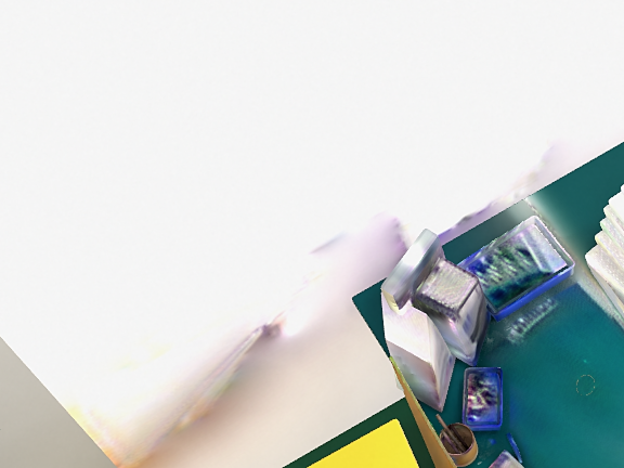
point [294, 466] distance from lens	4.95 m
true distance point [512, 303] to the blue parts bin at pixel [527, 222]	0.25 m
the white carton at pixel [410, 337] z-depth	4.04 m
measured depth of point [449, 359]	4.15 m
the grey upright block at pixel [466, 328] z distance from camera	4.08 m
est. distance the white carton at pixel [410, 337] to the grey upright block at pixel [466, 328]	0.15 m
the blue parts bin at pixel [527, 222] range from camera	4.27 m
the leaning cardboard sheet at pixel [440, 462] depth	4.31 m
